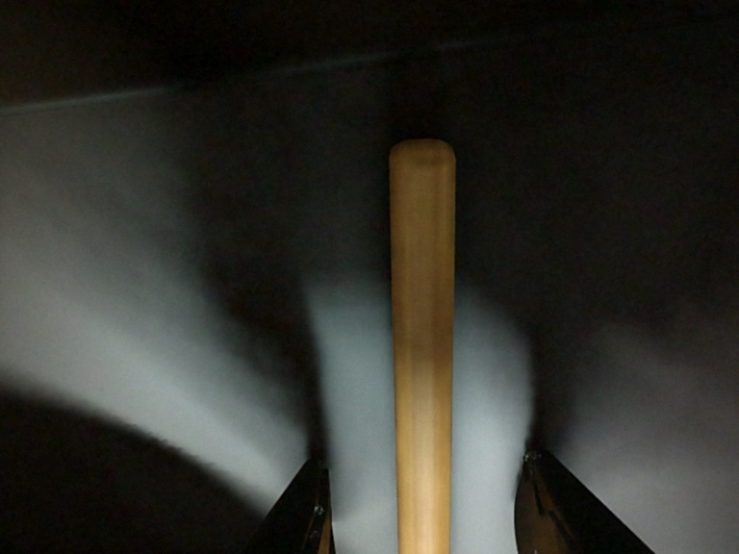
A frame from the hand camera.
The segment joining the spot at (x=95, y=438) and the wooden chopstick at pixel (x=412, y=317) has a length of 0.051 m.
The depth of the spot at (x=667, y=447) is 0.091 m.
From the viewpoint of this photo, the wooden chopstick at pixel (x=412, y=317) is 0.073 m away.
